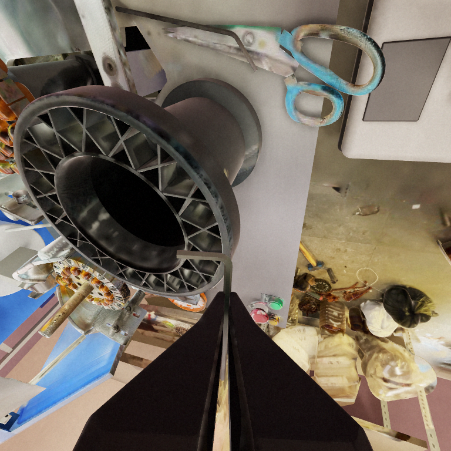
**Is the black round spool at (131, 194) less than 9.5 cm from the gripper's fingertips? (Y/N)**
N

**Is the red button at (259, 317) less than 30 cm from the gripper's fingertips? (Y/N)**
N

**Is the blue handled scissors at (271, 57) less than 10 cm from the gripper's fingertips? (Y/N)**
N

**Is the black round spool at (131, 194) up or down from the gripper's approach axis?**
up

